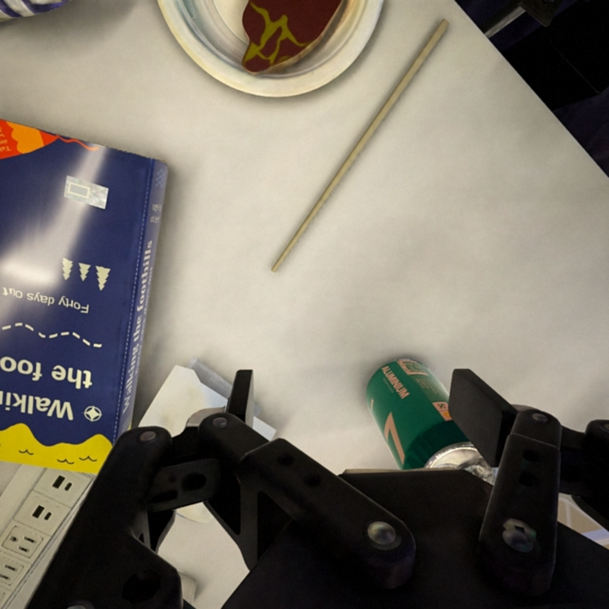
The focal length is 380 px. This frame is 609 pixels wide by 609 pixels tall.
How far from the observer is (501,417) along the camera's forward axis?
12.5 cm

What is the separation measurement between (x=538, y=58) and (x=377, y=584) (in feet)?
1.685

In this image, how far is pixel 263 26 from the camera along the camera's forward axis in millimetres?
251

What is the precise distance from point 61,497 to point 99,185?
287 millimetres

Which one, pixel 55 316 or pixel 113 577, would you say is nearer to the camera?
pixel 113 577

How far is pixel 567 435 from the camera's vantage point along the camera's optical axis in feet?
0.385

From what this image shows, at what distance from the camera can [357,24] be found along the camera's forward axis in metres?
0.258

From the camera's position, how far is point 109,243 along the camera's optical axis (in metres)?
0.255

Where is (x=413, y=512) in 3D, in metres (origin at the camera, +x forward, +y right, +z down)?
(0.082, 0.023, 0.045)

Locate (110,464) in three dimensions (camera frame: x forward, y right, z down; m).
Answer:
(0.091, -0.046, 0.038)

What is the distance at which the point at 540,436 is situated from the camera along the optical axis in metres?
0.106

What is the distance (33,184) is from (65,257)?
0.048m

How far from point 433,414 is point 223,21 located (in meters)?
0.300

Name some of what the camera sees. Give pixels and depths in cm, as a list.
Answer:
- wooden stick (328,191): 29.4 cm

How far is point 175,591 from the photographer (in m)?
0.062

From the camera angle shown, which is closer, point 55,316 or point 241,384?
point 241,384

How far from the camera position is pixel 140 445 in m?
0.099

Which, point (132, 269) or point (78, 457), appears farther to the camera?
point (78, 457)
